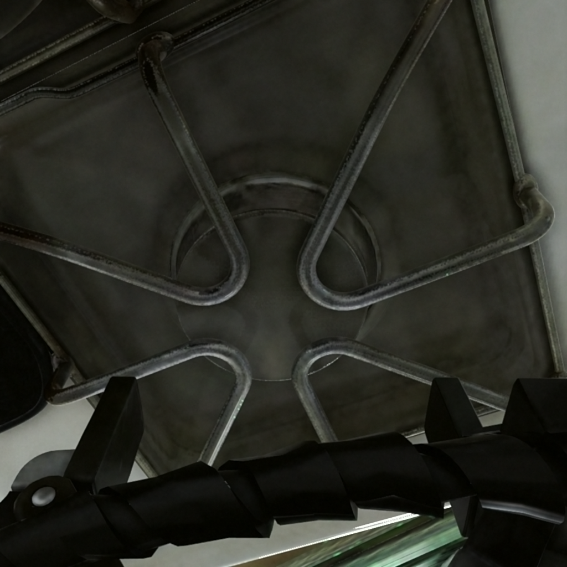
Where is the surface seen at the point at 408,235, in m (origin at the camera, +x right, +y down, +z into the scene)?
(0.058, -0.022, 0.230)

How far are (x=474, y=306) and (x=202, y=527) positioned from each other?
0.208m

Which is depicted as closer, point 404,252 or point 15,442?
point 404,252

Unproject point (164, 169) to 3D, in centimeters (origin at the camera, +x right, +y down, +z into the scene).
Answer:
(-5.1, -4.9, 21.6)

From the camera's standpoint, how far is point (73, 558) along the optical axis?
7.0cm

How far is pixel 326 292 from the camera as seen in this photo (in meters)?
0.180

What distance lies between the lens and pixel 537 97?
0.184m

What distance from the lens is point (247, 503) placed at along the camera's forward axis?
7.3cm

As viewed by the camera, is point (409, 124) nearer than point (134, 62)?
No

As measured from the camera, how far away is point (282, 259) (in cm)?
19.9

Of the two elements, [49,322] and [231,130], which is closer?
[231,130]

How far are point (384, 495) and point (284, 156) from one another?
0.160 meters

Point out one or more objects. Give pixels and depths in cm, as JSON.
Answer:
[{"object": "grate", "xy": [544, 218], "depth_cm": 17.2}]

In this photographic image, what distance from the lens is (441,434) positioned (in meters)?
0.137

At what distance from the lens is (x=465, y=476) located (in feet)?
0.253

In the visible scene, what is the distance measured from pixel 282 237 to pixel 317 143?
0.046m

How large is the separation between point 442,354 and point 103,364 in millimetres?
174

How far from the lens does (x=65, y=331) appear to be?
236 millimetres
